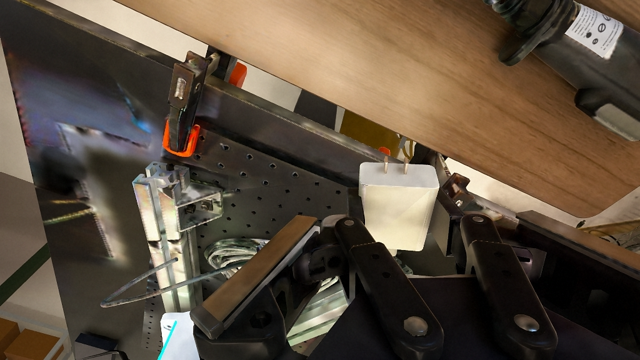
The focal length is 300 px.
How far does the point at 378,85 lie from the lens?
268 millimetres

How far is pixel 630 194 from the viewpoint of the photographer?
1126mm

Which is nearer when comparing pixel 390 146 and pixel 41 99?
pixel 41 99

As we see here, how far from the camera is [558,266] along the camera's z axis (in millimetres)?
109

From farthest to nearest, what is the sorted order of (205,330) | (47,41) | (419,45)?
(47,41) > (419,45) > (205,330)

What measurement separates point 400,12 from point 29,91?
36.4 cm

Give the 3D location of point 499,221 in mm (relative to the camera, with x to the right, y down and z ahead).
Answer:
(207, 48, 344)

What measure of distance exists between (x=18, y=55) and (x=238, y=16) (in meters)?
0.217

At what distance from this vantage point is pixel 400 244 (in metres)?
0.168

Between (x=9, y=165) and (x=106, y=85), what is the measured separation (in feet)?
5.265

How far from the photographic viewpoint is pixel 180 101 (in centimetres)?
24.1

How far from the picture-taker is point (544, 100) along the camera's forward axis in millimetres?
262

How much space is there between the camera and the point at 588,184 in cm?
30.8

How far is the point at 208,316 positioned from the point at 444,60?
0.258m

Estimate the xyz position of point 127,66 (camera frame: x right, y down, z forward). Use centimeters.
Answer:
(-17.7, -10.4, 27.3)

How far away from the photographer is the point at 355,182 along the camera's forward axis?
1.080ft

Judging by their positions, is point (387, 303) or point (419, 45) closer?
point (387, 303)
